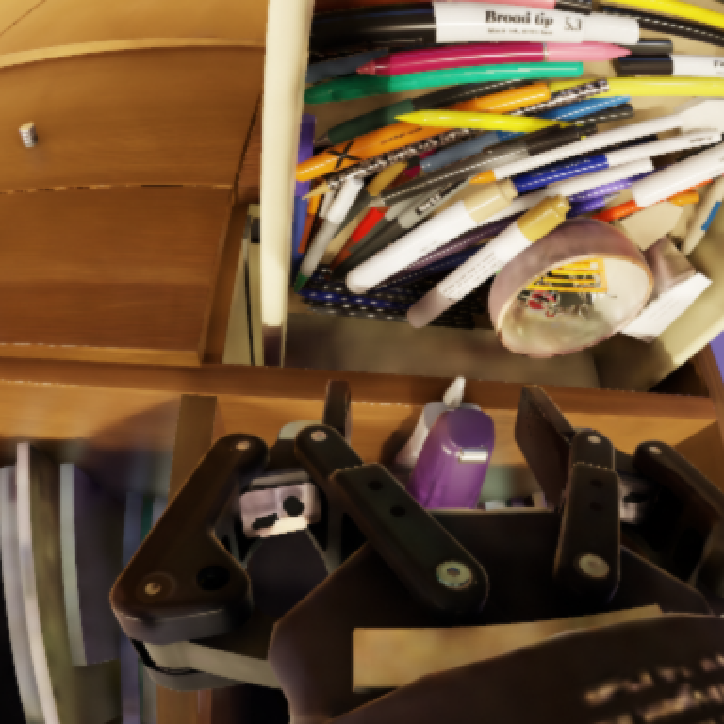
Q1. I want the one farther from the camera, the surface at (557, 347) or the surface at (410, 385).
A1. the surface at (557, 347)

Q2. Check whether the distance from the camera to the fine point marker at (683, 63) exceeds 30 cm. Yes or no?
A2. no

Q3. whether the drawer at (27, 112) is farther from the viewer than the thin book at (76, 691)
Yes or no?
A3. yes

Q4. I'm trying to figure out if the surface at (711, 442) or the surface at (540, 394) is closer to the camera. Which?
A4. the surface at (540, 394)

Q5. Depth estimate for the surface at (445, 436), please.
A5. 21.4 cm

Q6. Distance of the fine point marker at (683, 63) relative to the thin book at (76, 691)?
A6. 53.2 cm

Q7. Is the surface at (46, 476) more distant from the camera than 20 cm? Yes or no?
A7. yes

